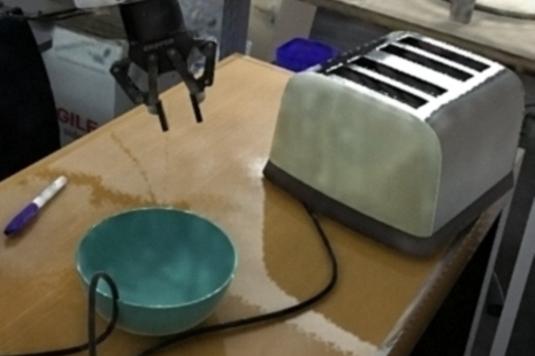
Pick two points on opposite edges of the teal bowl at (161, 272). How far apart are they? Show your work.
Actual size ≈ 16.7 cm
Edge pixels: (78, 271), (234, 271)
Size in the image = 234 - 78 = 156 px
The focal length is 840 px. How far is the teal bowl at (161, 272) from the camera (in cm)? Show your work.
Distance from the camera = focal length × actual size / size in the image = 840 × 16.7 / 156 = 89.9 cm
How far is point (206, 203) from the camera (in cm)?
110.5
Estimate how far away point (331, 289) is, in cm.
96.8
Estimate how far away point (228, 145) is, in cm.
125.1
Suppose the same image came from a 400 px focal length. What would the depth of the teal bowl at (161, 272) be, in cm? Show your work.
Distance from the camera = focal length × actual size / size in the image = 400 × 16.7 / 156 = 42.8 cm
